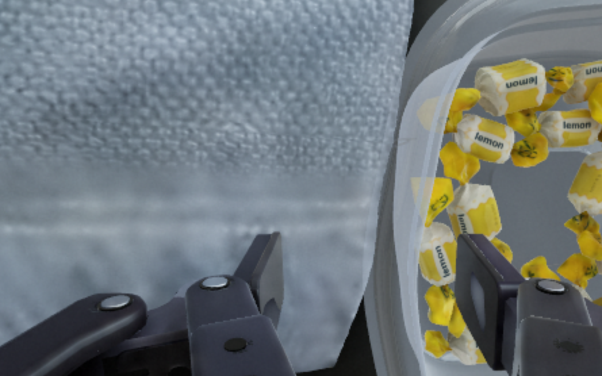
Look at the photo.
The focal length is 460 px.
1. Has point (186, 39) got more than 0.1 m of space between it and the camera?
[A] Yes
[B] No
[A]
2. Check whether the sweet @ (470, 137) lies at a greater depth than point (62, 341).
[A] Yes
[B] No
[A]
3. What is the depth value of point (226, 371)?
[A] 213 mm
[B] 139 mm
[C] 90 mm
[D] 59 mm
[D]
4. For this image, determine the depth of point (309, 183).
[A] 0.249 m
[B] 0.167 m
[B]
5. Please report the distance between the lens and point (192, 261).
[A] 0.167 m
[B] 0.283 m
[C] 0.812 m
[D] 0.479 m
[A]
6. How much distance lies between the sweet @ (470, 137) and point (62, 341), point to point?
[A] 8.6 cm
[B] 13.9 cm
[B]
